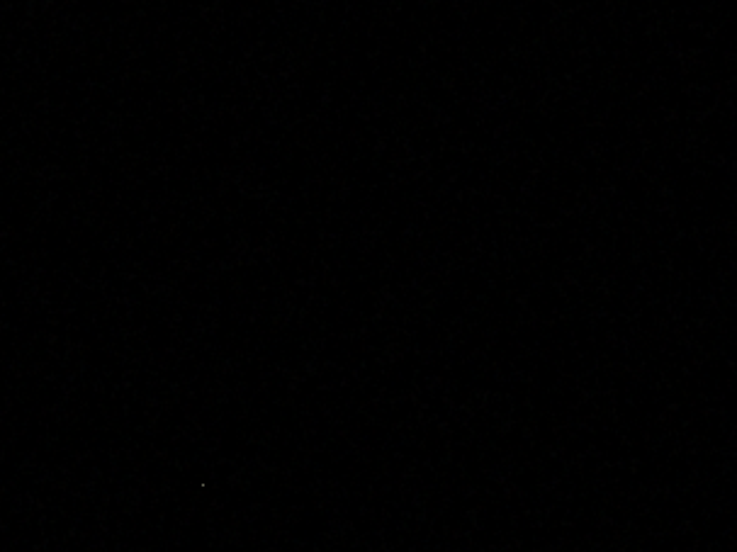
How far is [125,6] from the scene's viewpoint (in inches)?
129.61

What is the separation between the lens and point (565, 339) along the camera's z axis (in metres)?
3.499

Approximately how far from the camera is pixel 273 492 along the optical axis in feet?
13.257

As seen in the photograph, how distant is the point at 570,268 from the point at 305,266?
1.193 ft

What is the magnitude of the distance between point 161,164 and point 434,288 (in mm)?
360

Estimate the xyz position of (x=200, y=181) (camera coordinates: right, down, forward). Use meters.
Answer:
(-0.202, -0.114, 3.510)

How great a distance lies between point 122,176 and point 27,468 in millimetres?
817

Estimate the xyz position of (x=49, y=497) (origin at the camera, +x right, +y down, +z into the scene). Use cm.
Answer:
(-47.1, 32.7, 429.2)

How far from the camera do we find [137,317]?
12.488 feet

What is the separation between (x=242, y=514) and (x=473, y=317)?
2.376 feet

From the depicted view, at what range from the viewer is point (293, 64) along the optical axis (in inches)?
128.63

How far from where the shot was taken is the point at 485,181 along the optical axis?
331.1cm

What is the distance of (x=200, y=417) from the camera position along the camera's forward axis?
395.0 cm

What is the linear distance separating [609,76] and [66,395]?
1.216 metres

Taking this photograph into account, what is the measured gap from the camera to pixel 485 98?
10.479 ft

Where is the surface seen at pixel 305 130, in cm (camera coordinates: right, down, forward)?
(-7.3, -16.7, 335.5)

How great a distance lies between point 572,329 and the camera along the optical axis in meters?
3.477
